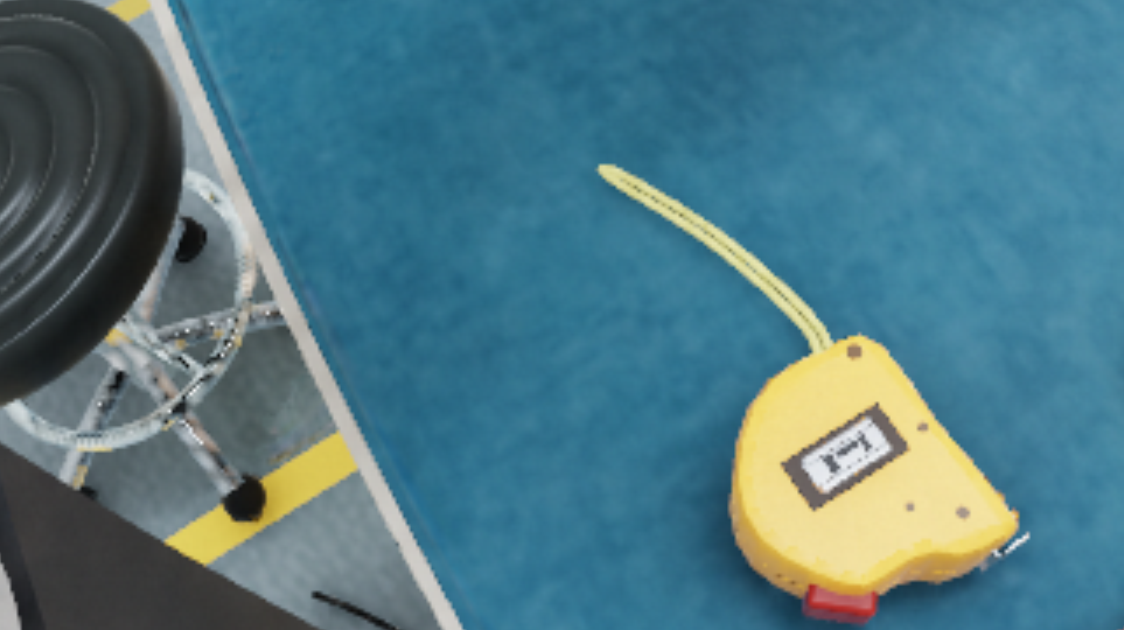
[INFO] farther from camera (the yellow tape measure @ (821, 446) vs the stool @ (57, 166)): stool
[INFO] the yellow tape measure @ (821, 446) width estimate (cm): 6.5
